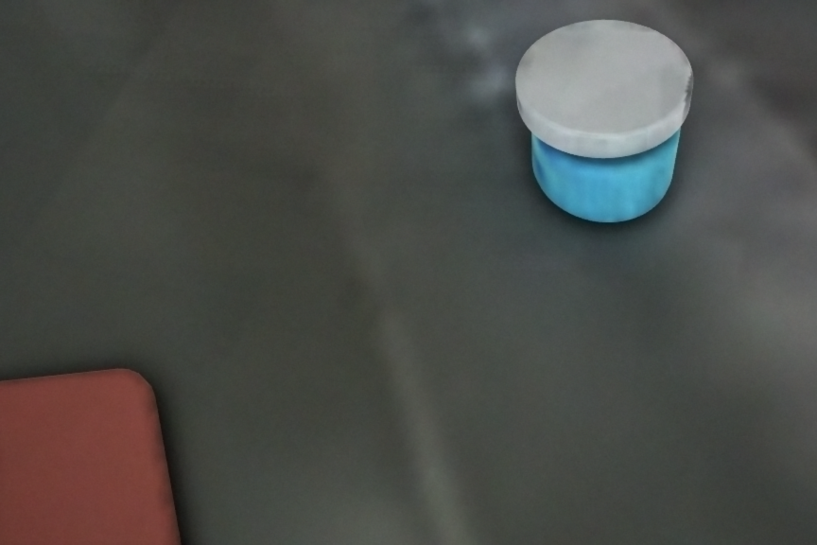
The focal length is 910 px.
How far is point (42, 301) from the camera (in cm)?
40.4
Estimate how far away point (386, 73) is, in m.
0.457
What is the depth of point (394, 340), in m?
0.373
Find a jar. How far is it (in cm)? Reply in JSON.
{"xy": [576, 91], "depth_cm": 36.6}
